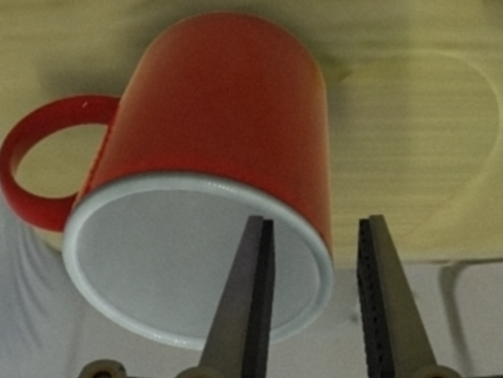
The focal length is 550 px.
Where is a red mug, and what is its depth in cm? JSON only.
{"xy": [224, 119], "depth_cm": 14.7}
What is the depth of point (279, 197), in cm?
13.5
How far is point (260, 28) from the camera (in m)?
0.19
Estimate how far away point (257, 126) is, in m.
0.15
